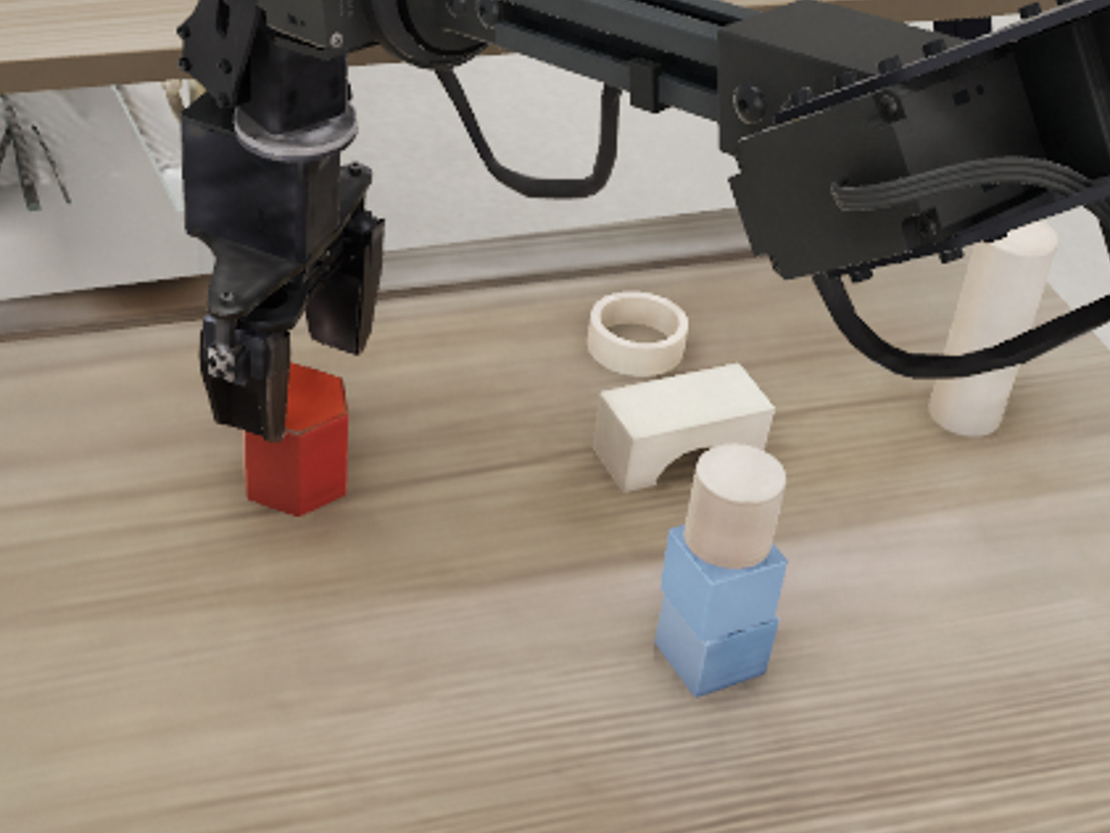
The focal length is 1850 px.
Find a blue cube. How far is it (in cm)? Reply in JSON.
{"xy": [705, 604], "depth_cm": 60.0}
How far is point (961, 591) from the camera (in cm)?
67.6
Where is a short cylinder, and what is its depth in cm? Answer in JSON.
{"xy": [729, 478], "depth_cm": 58.5}
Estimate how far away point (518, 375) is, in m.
0.754
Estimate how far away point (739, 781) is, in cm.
60.1
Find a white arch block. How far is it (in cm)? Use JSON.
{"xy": [686, 417], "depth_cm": 69.7}
